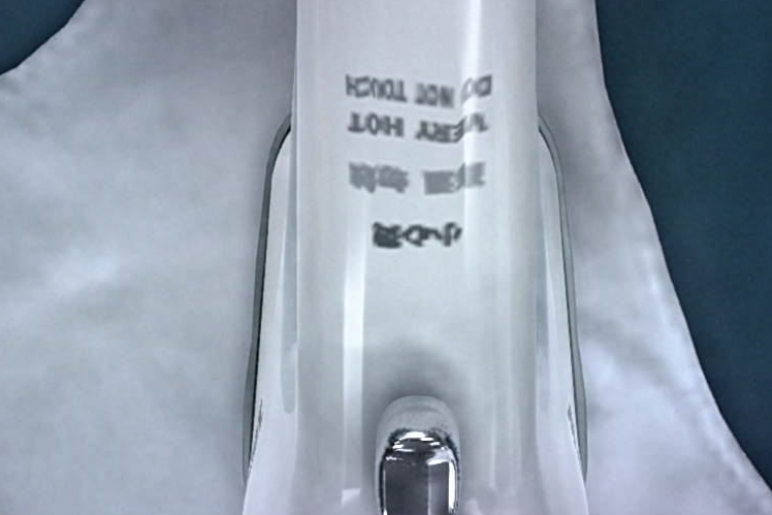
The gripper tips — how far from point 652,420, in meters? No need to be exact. 0.18
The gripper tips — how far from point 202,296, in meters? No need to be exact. 0.17
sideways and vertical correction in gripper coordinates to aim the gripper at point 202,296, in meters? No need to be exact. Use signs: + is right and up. -0.05, -0.06
